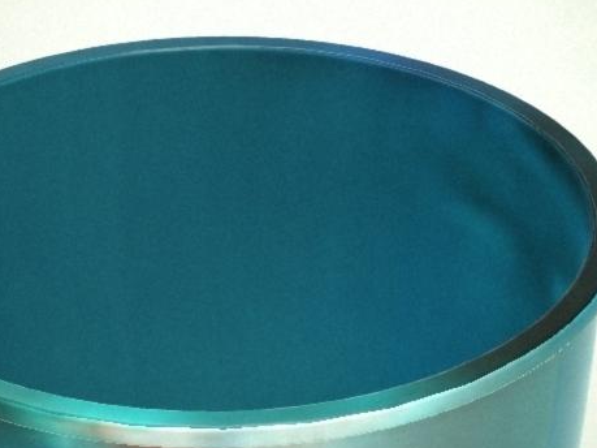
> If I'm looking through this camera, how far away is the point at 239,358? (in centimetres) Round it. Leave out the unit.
52
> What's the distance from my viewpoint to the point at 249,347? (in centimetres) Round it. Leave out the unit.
52
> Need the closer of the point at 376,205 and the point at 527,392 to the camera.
point at 527,392
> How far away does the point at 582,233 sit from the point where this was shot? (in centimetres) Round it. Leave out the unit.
47
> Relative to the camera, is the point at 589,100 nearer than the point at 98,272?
No.
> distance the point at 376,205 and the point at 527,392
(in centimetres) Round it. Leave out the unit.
8
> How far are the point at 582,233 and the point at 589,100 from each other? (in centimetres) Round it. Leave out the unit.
19
